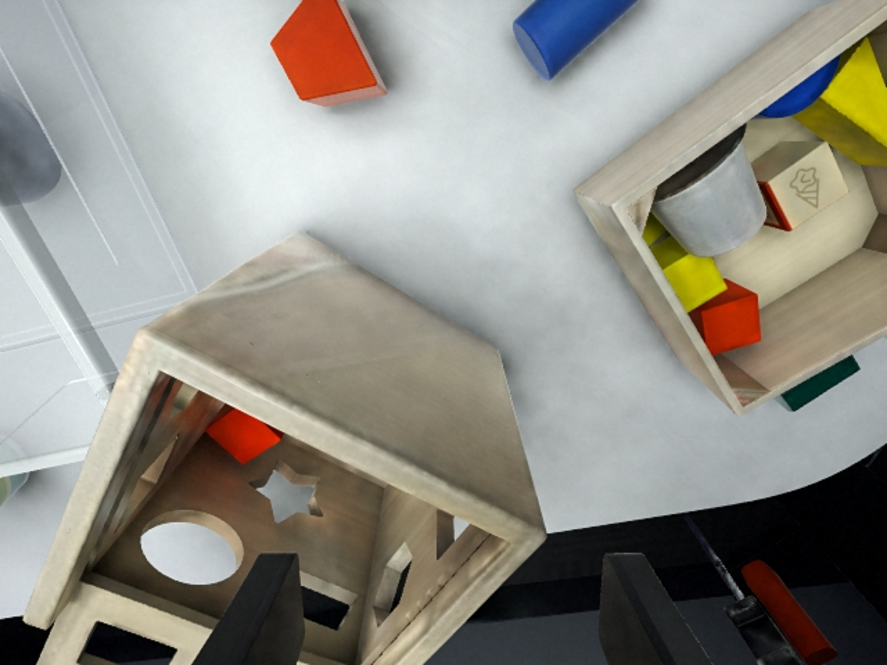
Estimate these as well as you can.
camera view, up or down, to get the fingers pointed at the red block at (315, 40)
up
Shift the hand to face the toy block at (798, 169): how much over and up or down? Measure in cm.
right 16.2, up 10.0
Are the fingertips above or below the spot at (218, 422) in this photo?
below
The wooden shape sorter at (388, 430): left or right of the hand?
left
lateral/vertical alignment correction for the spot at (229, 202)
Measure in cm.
left 11.8, up 8.8
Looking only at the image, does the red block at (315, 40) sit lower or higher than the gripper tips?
higher
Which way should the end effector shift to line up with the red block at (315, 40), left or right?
left
